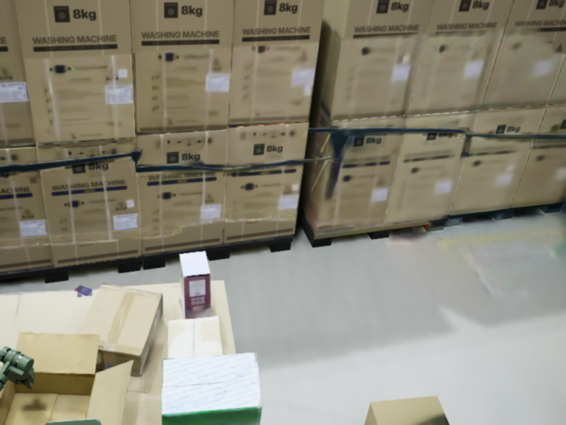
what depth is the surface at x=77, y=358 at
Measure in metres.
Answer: Around 2.85 m.
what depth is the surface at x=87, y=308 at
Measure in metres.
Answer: Around 3.34 m.
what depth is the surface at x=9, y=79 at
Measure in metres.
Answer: Around 3.77 m.
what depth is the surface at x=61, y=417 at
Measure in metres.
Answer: Around 2.81 m.
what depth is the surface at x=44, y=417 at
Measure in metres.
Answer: Around 2.79 m.
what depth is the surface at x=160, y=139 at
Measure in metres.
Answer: Around 4.28 m.
